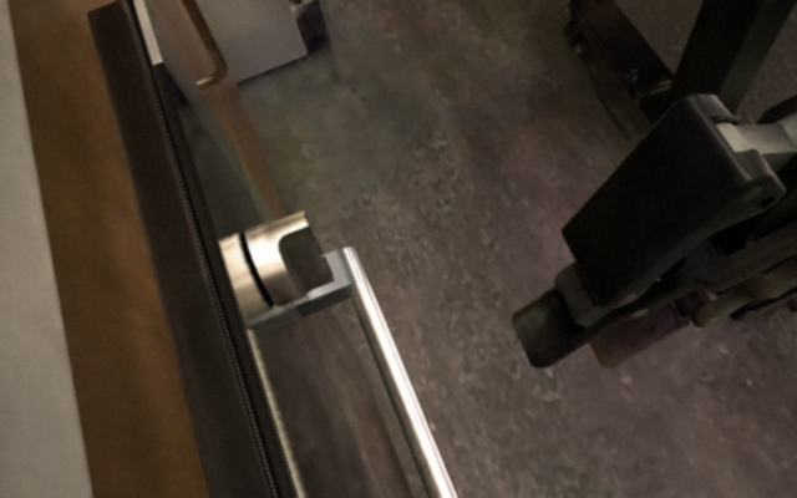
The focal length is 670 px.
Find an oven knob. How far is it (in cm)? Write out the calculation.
Position in the image: (294, 274)
Opposite edges: (269, 220), (304, 296)
Span in pixels = sqrt((304 - 269)**2 + (296 - 220)**2) = 84 px
Real span ~ 3.8 cm
Distance from the camera = focal length * real span / span in pixels = 670 * 3.8 / 84 = 30.3 cm
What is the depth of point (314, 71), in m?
1.21
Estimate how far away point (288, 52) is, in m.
1.20
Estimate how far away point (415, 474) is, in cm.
89.9
